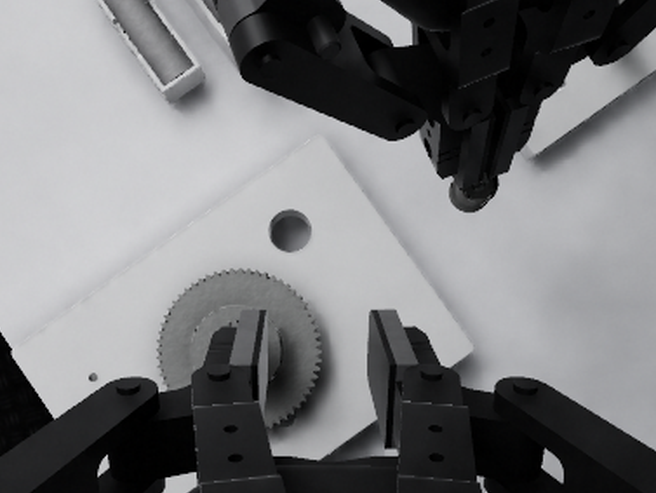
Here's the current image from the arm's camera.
The thin grey cylinder at [120, 2] is further than the point at [247, 446] by how much? I need it in mm. Tell me briefly.
=> It's 178mm deeper.
The point at [173, 206] is further than the point at [622, 464] by how much? I need it in mm. Tell me briefly.
=> It's 174mm deeper.
The point at [609, 331] is further than the point at [270, 359] by how much? I need it in mm. Tell me briefly.
=> It's 39mm deeper.
From the camera, how far is the point at [152, 199]? I need it in mm. Tell me briefly.
=> Its depth is about 297mm.
What's the distance to the point at [150, 135] from the camera position? I need it in mm. Tell me briefly.
=> Its depth is about 300mm.
